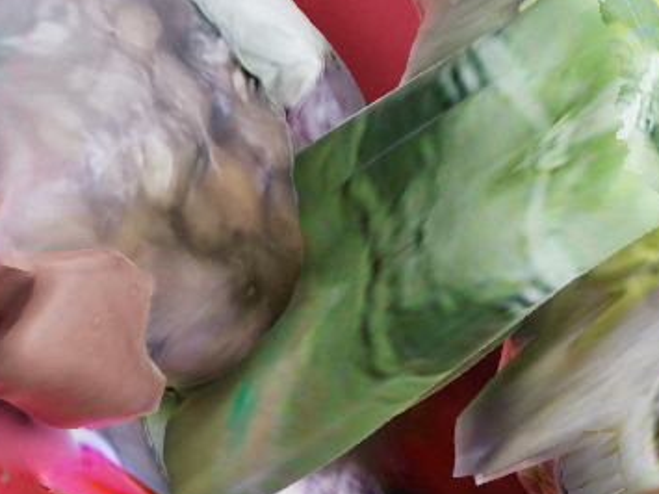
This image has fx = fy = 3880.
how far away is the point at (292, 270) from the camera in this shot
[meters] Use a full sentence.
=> The z-distance from the camera to the point at (292, 270) is 1.87 meters.
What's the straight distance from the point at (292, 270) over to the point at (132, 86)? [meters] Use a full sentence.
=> Between the point at (292, 270) and the point at (132, 86), the distance is 0.13 meters.
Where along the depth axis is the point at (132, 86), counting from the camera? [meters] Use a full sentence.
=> The point at (132, 86) sits 1.81 meters from the camera.
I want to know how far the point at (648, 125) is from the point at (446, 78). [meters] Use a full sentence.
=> The actual distance between the point at (648, 125) and the point at (446, 78) is close to 0.13 meters.
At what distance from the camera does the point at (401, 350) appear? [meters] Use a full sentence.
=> Measured from the camera, the point at (401, 350) is 1.79 meters away.
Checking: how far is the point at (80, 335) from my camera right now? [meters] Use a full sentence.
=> Looking through the camera, the point at (80, 335) is about 1.74 meters away.
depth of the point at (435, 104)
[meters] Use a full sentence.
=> The estimated depth of the point at (435, 104) from the camera is 1.83 meters.
